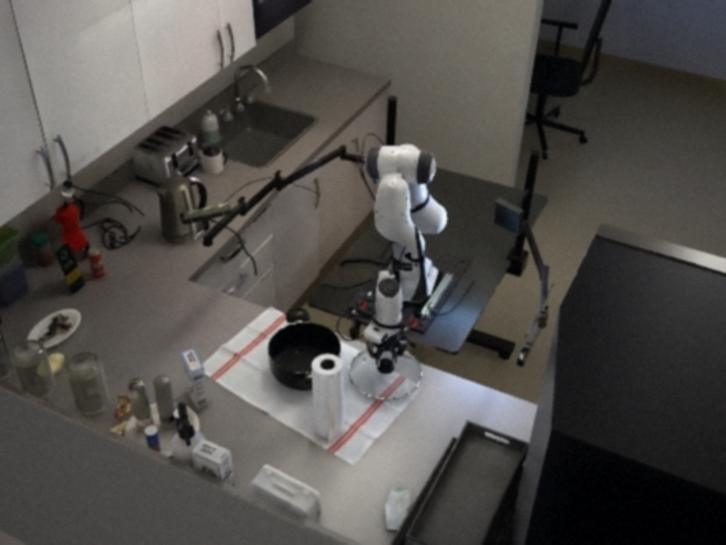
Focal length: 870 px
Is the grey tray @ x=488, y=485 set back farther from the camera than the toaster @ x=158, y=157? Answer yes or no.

No.

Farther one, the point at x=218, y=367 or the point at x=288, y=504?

The point at x=218, y=367.

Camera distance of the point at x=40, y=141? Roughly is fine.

2.8 m.

